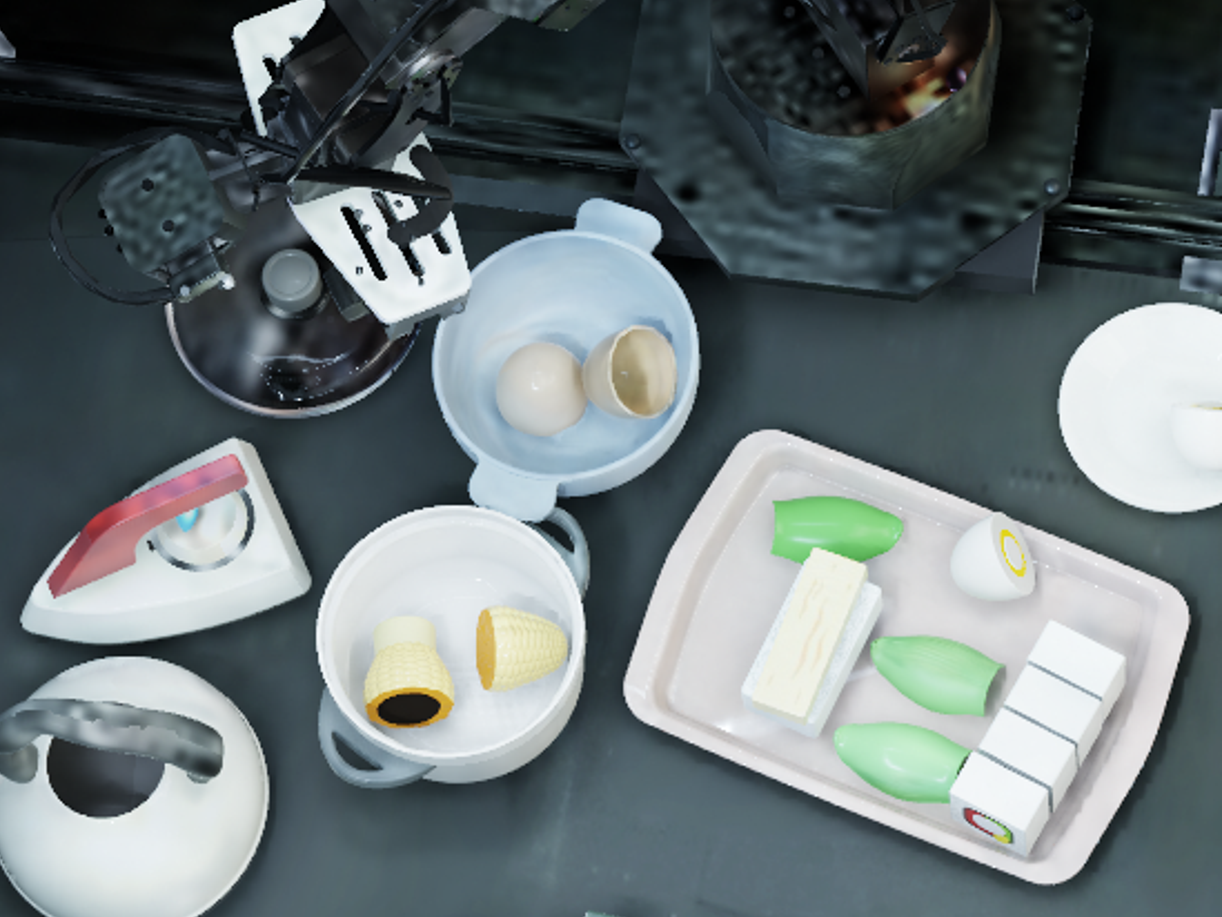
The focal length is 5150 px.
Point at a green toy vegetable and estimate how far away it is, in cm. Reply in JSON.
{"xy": [907, 755], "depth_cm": 223.3}
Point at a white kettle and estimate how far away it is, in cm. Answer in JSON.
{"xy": [139, 777], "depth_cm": 228.7}
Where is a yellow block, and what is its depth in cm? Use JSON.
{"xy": [840, 593], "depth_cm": 224.4}
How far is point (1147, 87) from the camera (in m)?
2.36
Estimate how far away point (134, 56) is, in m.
2.44
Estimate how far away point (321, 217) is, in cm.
215.0
